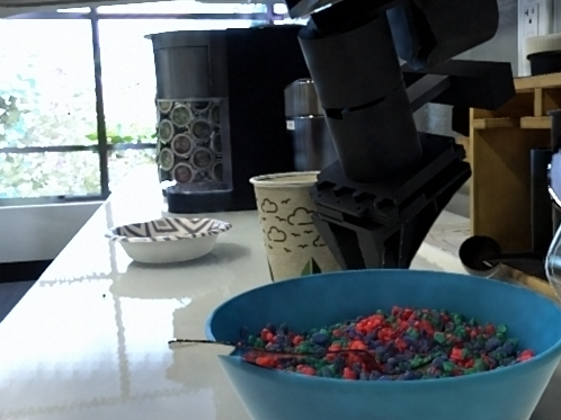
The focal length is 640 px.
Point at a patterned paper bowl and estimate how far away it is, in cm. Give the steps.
Location: (194, 240)
Edge pixels: (108, 239), (216, 239)
Size in the image = 216 - 108 = 108 px
Physical size ≈ 12.4 cm
Distance from the camera = focal length × physical size / size in the image = 640 × 12.4 / 108 = 73.5 cm
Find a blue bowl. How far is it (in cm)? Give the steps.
Location: (477, 411)
Edge pixels: (233, 387), (544, 387)
Size in the image = 544 - 233 = 311 px
Physical size ≈ 12.9 cm
Distance from the camera = focal length × physical size / size in the image = 640 × 12.9 / 311 = 26.5 cm
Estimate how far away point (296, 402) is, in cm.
24.8
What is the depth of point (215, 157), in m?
1.423
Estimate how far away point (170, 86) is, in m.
1.125
